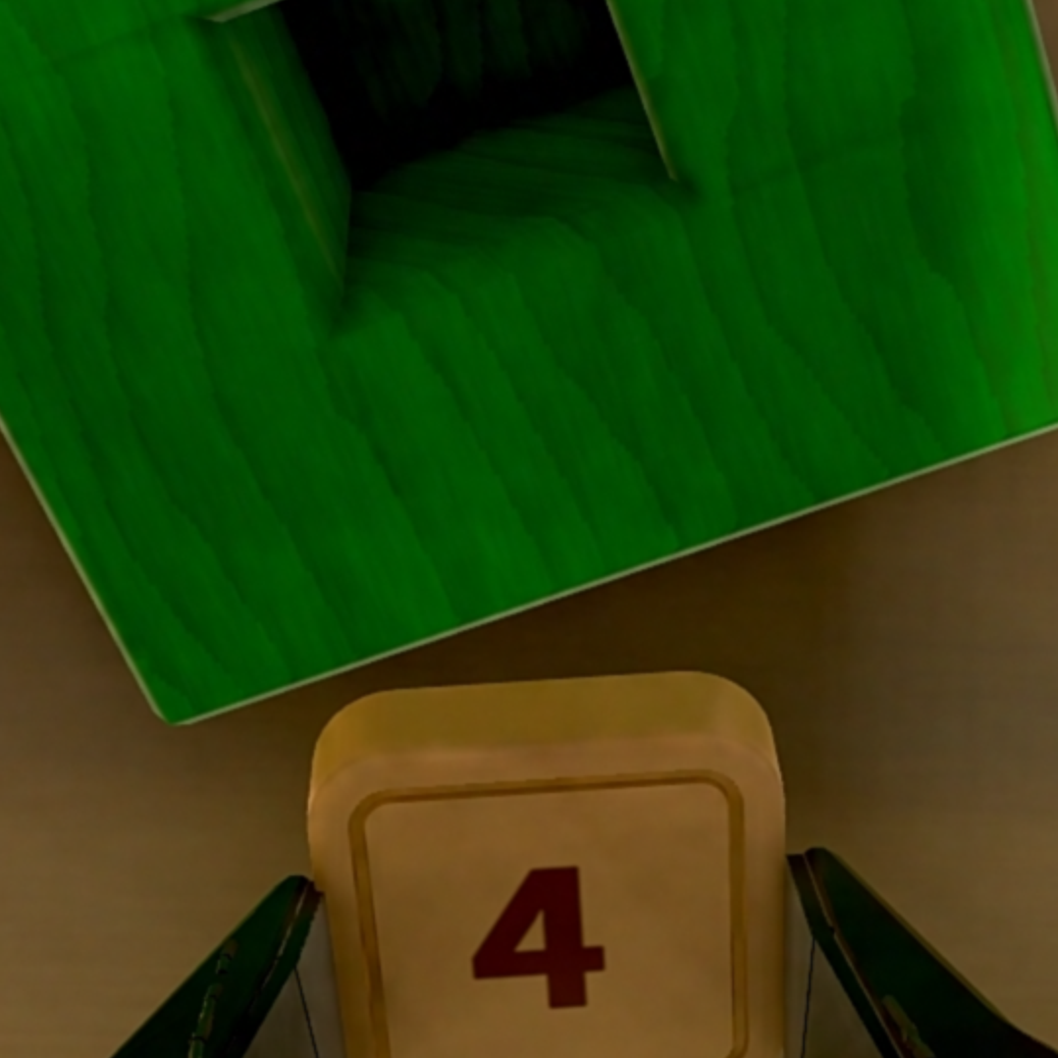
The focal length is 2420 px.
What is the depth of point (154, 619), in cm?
17.5
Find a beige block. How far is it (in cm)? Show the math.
Location: (638, 819)
Endpoints: (327, 910), (784, 881)
Size in the image = sqrt((784 - 327)^2 + (910 - 881)^2) = 458 px
Physical size: about 2.7 cm
Distance = focal length * physical size / size in the image = 2420 * 2.7 / 458 = 14.3 cm
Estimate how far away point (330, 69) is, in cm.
18.2
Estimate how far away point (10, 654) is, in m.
0.218
